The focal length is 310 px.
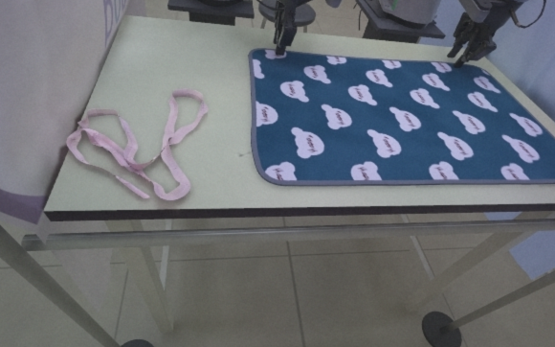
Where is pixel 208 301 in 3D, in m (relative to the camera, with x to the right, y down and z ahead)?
(-0.242, 0.446, 1.051)

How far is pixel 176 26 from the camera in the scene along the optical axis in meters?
0.759

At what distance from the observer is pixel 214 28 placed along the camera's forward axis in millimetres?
783

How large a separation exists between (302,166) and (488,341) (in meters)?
1.141

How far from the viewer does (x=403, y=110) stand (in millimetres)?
657

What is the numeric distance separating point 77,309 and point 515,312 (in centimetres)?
149.2

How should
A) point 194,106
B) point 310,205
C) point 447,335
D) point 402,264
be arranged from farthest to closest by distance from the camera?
point 402,264 > point 447,335 > point 194,106 > point 310,205

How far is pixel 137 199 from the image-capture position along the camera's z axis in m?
0.416

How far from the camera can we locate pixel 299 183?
0.475m

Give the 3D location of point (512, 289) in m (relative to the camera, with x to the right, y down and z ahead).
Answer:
(0.982, 0.484, 1.274)

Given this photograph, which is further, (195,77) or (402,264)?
(402,264)

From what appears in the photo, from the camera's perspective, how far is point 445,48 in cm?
92.6

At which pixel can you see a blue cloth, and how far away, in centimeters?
(417, 101), 69.2 centimeters

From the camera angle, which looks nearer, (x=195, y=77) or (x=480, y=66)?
(x=195, y=77)

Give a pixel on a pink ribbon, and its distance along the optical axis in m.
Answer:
(179, 175), 0.451 m

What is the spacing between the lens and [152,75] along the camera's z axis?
61.1 cm

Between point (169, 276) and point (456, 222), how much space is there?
941mm

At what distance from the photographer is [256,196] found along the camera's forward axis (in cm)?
45.1

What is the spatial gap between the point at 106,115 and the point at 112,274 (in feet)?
2.517
